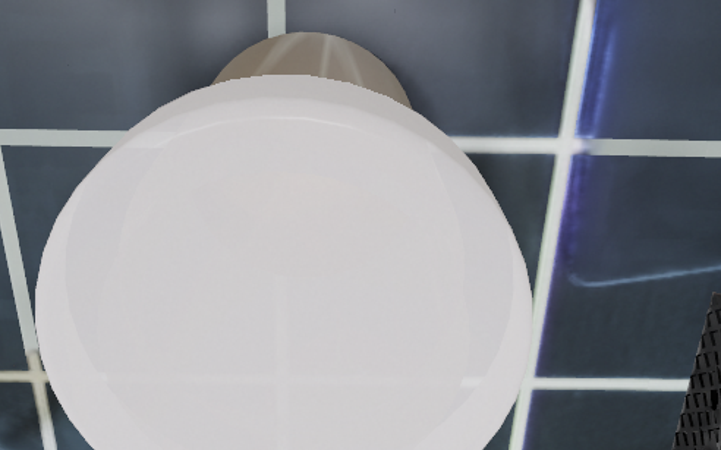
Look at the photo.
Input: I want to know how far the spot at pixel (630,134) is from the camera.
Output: Around 252 millimeters.
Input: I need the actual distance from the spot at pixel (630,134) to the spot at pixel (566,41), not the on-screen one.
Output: Around 40 millimeters.
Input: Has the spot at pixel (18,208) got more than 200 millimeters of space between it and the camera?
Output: Yes.
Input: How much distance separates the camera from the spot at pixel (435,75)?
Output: Around 241 millimeters.
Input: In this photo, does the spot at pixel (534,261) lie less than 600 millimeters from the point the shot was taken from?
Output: Yes.
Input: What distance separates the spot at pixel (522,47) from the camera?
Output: Around 239 millimeters.
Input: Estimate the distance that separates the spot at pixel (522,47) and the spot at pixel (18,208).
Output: Around 184 millimeters.
